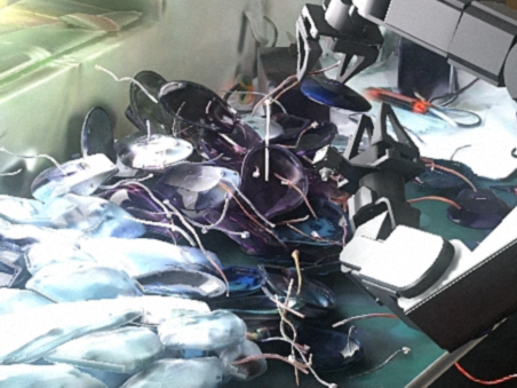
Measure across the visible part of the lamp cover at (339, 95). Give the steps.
Actual span ≈ 9.9 cm
Edges: (302, 83), (371, 106)
Span in pixels = √((371 - 302)² + (106 - 83)²) = 73 px
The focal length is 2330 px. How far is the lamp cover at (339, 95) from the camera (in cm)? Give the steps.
Depth = focal length × actual span / span in pixels = 2330 × 9.9 / 73 = 316.0 cm
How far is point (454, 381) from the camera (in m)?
4.364
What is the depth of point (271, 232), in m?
3.096
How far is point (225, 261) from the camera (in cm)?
311.0
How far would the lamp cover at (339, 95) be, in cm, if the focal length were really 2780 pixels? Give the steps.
Depth = focal length × actual span / span in pixels = 2780 × 9.9 / 73 = 377.0 cm
